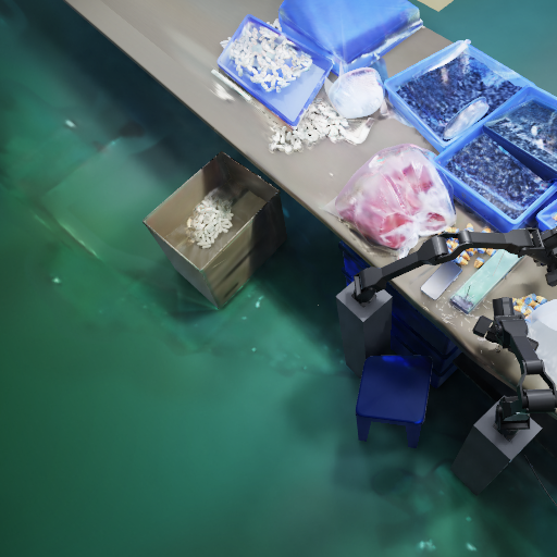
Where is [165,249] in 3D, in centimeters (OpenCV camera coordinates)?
(-54.4, -13.9, 275.9)

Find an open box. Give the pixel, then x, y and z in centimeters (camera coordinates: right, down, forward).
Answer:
(188, 196), at (-43.8, -40.1, 278.6)

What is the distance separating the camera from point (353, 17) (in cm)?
255.4

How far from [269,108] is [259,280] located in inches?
34.68

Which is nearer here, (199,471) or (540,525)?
(540,525)

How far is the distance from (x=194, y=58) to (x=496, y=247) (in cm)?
174.4

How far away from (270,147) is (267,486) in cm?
142.9

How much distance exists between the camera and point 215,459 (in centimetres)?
251.0

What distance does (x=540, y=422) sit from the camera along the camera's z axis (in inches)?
81.61

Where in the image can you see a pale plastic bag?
(353,89)

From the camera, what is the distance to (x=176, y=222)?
2.82 meters

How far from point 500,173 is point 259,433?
4.823 feet

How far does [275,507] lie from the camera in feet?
7.81

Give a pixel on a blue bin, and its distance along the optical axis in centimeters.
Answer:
(430, 134), 218.8 centimeters

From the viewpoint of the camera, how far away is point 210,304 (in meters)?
2.88

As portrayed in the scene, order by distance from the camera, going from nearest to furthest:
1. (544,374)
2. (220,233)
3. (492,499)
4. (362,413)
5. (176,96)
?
(544,374), (362,413), (492,499), (176,96), (220,233)

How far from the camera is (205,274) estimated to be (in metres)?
2.54

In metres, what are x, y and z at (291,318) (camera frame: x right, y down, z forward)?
(0.061, 0.193, 2.780)

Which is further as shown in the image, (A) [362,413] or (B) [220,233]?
(B) [220,233]

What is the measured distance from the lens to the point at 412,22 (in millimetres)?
2542

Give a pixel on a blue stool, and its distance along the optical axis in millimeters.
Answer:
(394,378), 2161 millimeters
